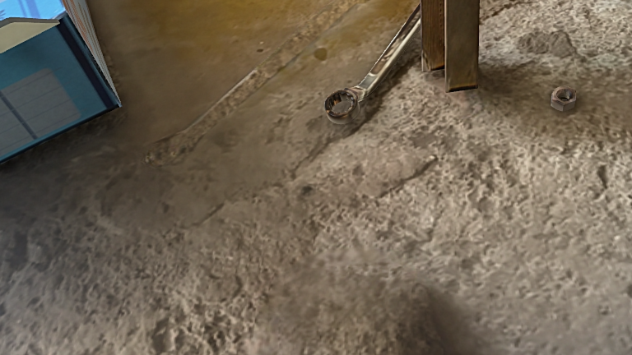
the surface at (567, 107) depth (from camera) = 510 millimetres.
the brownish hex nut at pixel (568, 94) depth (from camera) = 514 millimetres.
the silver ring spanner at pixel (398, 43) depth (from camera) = 569 millimetres.
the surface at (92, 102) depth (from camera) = 562 millimetres.
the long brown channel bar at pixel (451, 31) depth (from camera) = 487 millimetres.
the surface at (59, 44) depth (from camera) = 515 millimetres.
